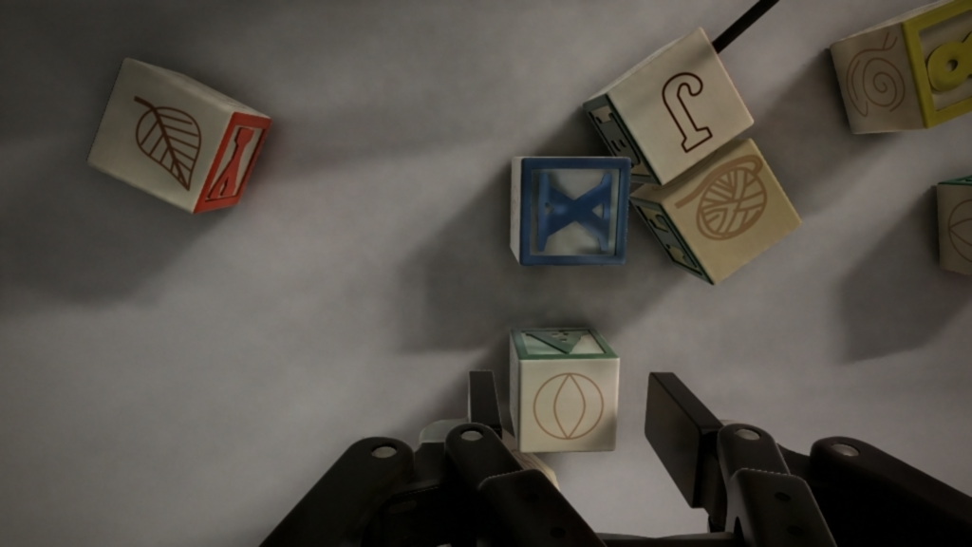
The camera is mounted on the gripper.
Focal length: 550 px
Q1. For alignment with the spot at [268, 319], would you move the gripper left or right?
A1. Left.

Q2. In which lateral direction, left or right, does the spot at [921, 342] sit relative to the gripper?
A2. Right.

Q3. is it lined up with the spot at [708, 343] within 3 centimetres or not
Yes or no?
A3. No.

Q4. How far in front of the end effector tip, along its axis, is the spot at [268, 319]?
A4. Around 2.5 centimetres.

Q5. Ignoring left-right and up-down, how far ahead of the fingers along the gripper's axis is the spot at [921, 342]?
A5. Around 2.5 centimetres.

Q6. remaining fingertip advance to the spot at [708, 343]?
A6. Around 2.5 centimetres.

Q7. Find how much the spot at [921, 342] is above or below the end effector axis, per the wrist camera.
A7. Up 0.8 centimetres.

